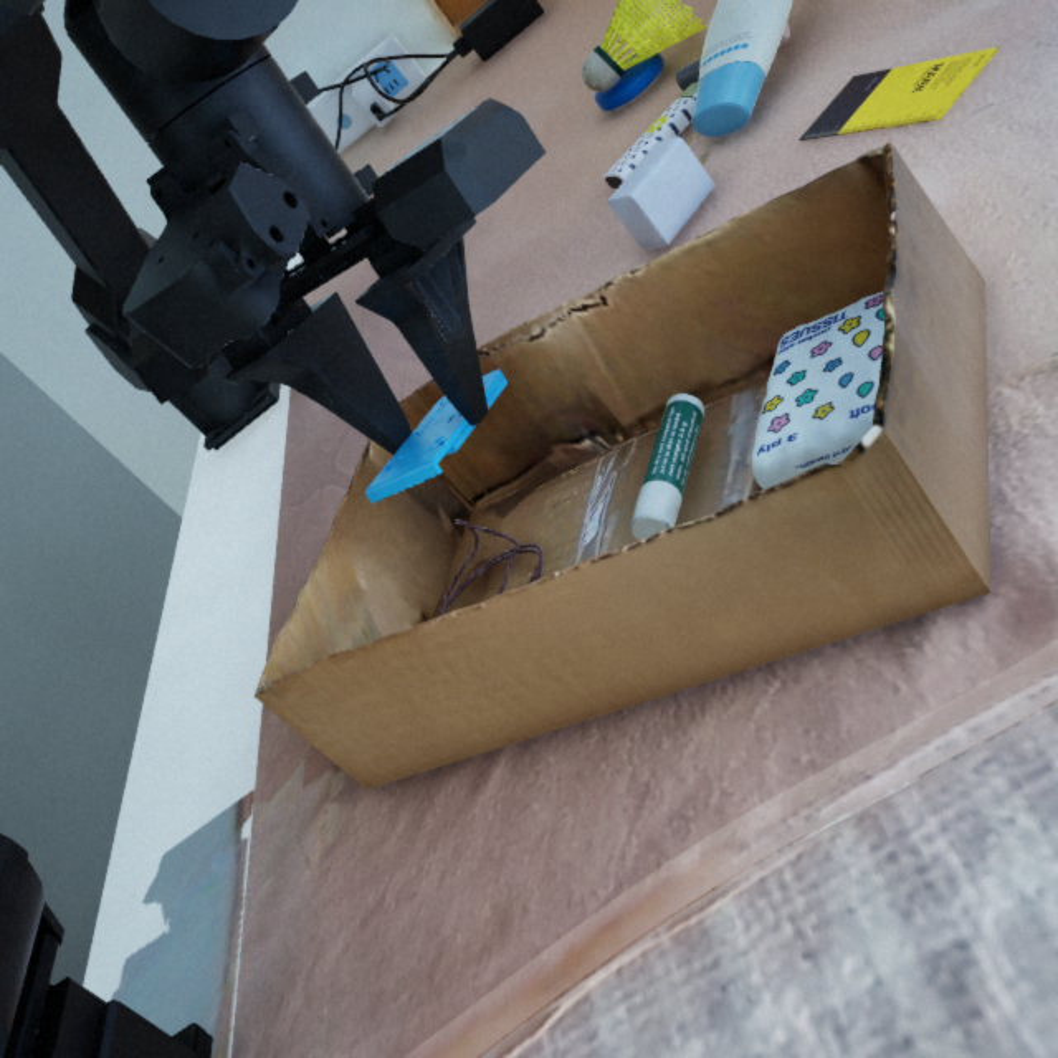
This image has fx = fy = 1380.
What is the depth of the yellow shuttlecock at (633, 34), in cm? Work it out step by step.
Real size ≈ 3.9 cm
Edge pixels: (615, 6), (647, 57)
Size in pixels = √((647 - 615)² + (57 - 6)²) = 60 px
Depth = focal length × real size / size in pixels = 1380 × 3.9 / 60 = 89.7 cm
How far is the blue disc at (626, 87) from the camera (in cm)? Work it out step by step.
Real size ≈ 5.3 cm
Edge pixels: (600, 108), (662, 59)
Size in pixels = √((662 - 600)² + (108 - 59)²) = 79 px
Depth = focal length × real size / size in pixels = 1380 × 5.3 / 79 = 92.6 cm
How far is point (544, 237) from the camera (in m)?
0.869
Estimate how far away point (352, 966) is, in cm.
47.8
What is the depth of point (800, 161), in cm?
70.0
